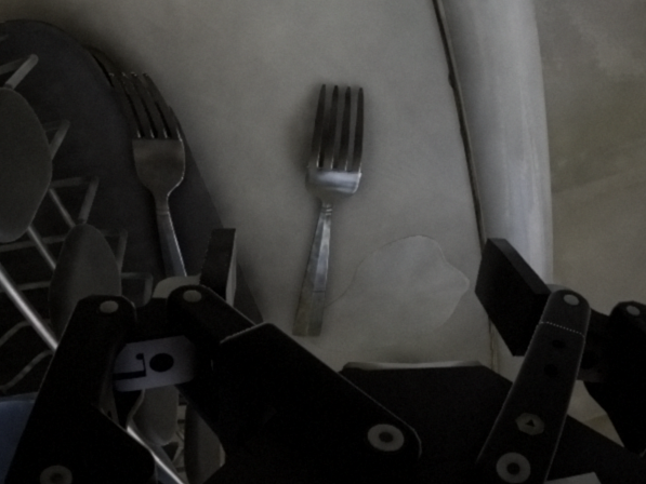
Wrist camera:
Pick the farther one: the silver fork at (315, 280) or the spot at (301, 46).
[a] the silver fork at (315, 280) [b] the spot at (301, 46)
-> [a]
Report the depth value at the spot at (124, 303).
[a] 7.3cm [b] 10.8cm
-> [b]
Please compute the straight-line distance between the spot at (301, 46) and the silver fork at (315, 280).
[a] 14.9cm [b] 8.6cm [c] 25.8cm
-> [a]
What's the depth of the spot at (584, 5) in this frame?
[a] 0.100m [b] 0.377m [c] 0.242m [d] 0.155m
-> [b]
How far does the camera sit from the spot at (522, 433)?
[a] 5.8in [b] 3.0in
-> [b]
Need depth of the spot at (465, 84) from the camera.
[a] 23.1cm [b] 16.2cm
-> [a]
